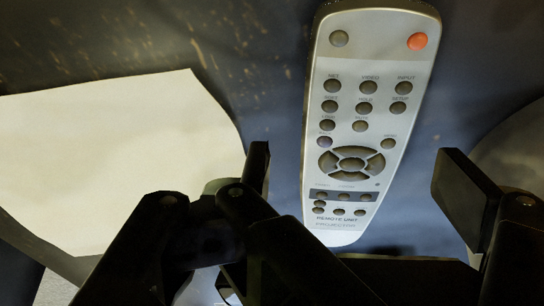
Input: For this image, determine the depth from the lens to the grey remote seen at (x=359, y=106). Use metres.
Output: Approximately 0.17 m.
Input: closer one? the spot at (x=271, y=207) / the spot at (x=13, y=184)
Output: That's the spot at (x=271, y=207).
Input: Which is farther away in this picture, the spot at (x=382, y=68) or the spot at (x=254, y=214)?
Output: The spot at (x=382, y=68) is further.
